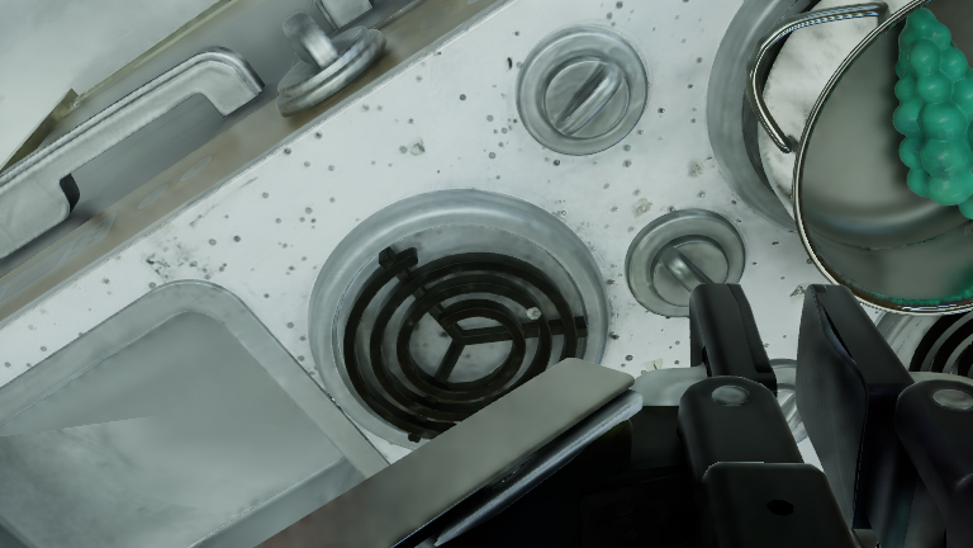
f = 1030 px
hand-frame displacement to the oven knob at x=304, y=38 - Left 145 millimeters, then up 4 millimeters, then forward 278 millimeters
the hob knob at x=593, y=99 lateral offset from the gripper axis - Left 23 millimeters
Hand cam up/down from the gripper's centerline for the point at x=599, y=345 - Down
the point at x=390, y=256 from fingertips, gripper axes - Left 105 millimeters, then down 80 millimeters, then forward 242 millimeters
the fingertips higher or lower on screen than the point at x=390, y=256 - Lower
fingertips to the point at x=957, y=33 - 285 millimeters
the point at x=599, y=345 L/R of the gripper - Left
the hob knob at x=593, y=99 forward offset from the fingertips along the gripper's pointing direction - 240 millimeters
